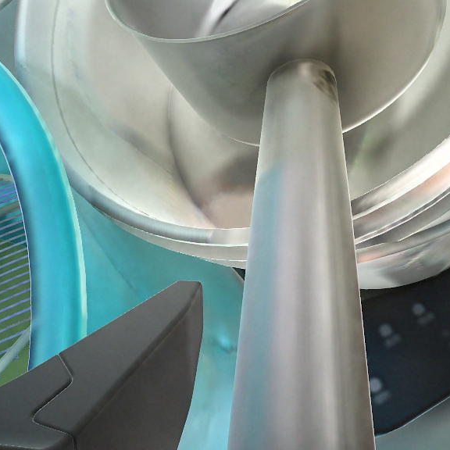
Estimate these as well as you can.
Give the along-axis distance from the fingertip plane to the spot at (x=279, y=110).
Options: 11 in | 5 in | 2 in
5 in
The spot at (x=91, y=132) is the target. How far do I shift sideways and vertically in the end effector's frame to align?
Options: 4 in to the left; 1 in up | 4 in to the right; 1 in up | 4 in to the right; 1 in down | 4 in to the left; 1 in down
4 in to the left; 1 in down
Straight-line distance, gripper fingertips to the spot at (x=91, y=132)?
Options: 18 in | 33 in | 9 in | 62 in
9 in
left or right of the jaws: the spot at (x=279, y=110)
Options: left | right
left
